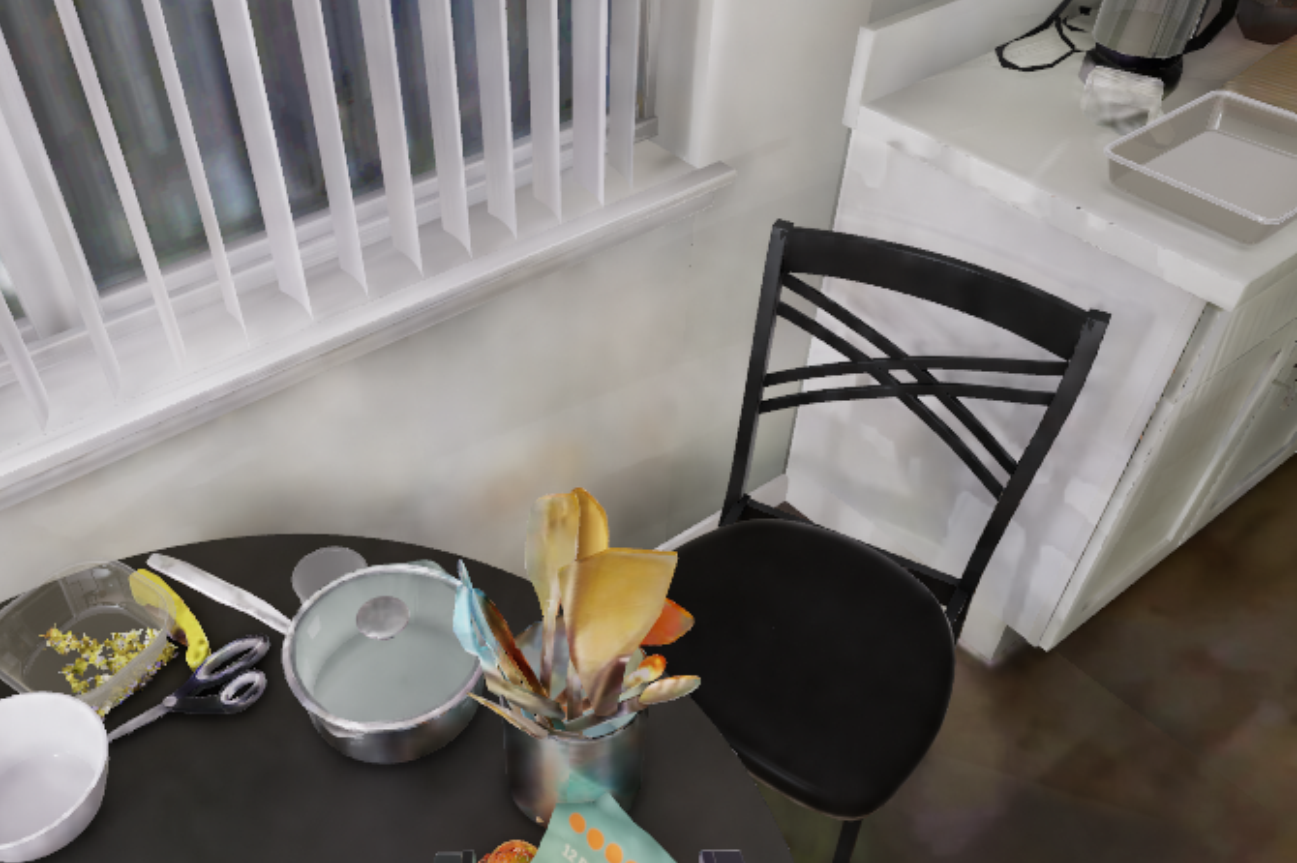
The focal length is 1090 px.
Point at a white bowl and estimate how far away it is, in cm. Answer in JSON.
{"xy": [22, 757], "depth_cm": 105.2}
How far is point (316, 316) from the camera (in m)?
1.344
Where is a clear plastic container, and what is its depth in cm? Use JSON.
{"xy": [88, 658], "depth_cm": 113.6}
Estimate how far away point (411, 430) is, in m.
1.540
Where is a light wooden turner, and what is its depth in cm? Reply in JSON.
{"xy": [552, 538], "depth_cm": 95.9}
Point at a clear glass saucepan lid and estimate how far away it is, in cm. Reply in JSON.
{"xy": [378, 660], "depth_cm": 101.7}
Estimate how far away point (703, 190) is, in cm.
156.9
